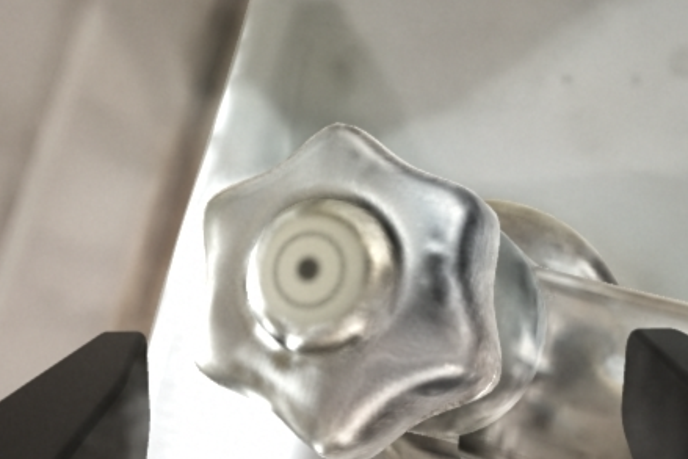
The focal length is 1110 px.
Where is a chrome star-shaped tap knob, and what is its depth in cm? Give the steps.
Location: (383, 332)
Edge pixels: (211, 195), (491, 388)
Size in the image = sqrt((491 - 211)^2 + (388 - 195)^2) = 340 px
Physical size: about 3.6 cm
Depth = focal length * physical size / size in the image = 1110 * 3.6 / 340 = 11.8 cm
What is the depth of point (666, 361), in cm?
9.4
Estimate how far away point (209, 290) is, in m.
0.120
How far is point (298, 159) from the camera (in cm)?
12.1
